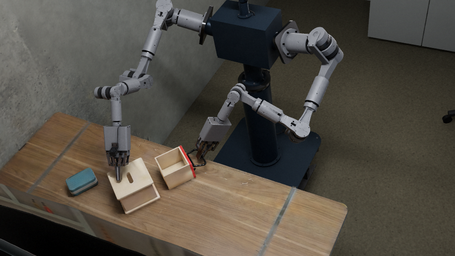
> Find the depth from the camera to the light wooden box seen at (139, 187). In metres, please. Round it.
Around 1.8 m
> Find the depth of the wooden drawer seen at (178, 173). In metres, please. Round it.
Around 1.9 m
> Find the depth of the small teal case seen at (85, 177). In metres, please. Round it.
Around 2.0 m
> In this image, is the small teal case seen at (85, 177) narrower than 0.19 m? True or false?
True
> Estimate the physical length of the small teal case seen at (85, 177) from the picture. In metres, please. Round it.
Around 0.1 m
